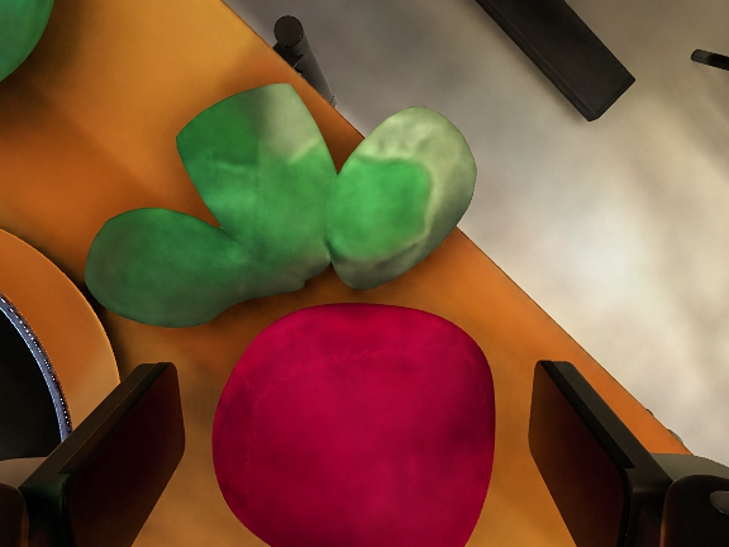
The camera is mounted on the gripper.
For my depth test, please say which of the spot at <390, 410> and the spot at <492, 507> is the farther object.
spot at <492, 507>
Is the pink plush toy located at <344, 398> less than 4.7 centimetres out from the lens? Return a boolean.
false
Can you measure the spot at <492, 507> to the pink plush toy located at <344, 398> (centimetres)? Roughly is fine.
7
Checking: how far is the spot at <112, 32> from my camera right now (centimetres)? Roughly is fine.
12
